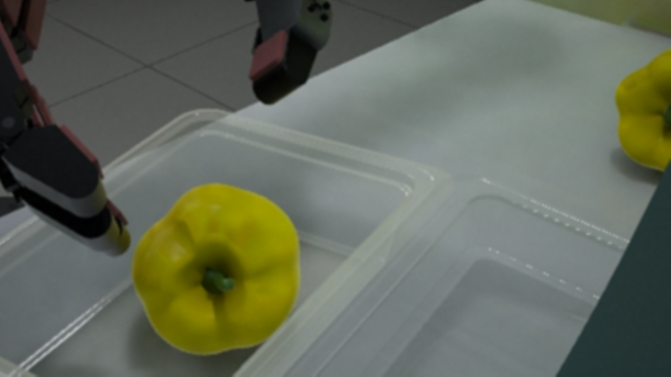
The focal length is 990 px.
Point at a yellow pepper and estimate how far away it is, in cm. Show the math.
Position in the image: (221, 236)
Endpoints: (158, 334), (282, 210)
Span in pixels = √((282 − 158)² + (334 − 210)²) = 175 px
Real span ≈ 8.0 cm
Distance from the camera = focal length × real span / span in pixels = 990 × 8.0 / 175 = 45.3 cm
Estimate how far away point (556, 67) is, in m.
0.70
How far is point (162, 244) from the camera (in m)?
0.44
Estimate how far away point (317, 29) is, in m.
0.47
